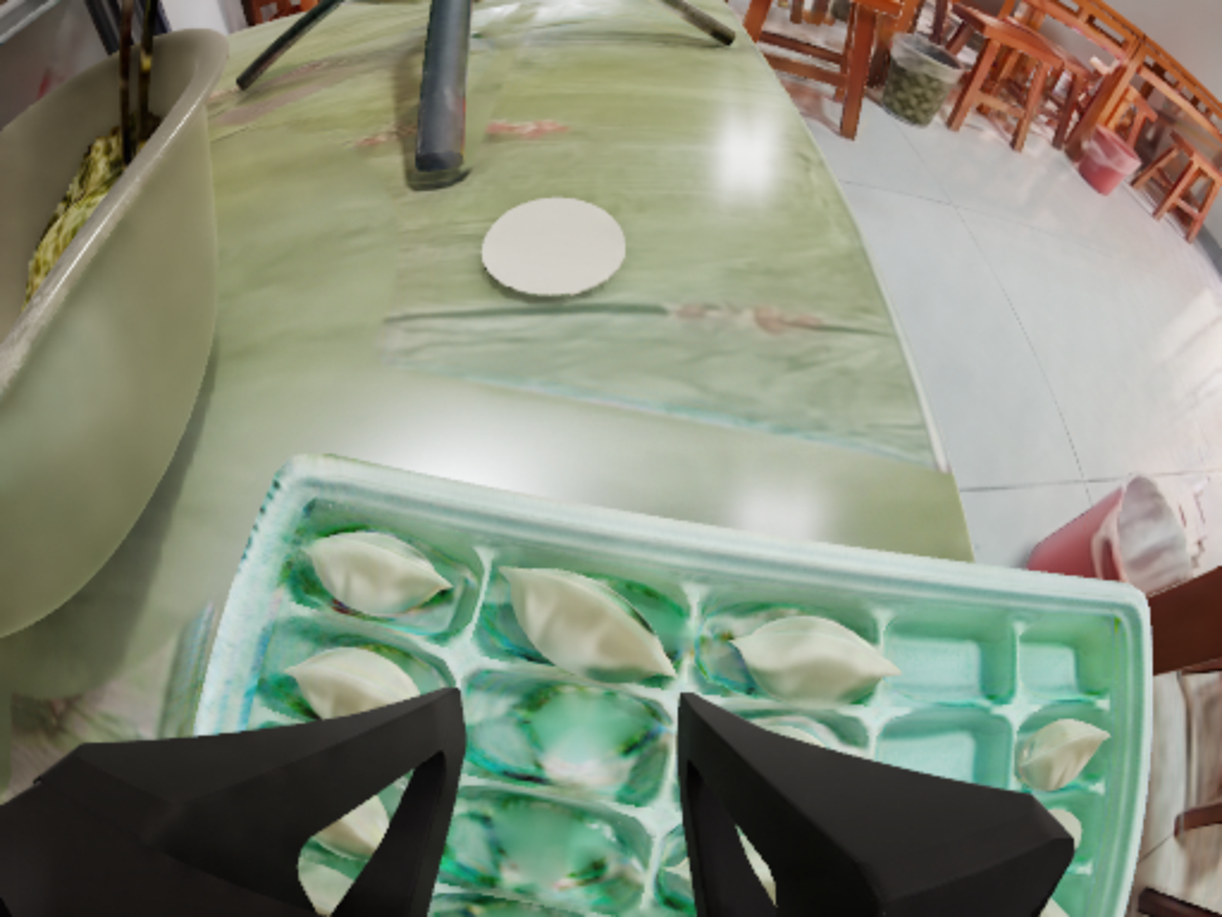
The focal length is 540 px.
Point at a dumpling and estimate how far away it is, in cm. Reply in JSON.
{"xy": [574, 612], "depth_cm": 14.1}
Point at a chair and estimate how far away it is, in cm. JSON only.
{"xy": [850, 79], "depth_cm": 107.0}
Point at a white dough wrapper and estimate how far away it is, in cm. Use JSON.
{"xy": [554, 259], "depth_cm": 22.7}
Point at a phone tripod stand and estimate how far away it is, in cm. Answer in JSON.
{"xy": [452, 53], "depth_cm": 23.9}
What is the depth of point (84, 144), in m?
0.162
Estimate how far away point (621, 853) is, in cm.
12.9
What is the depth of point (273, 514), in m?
0.138
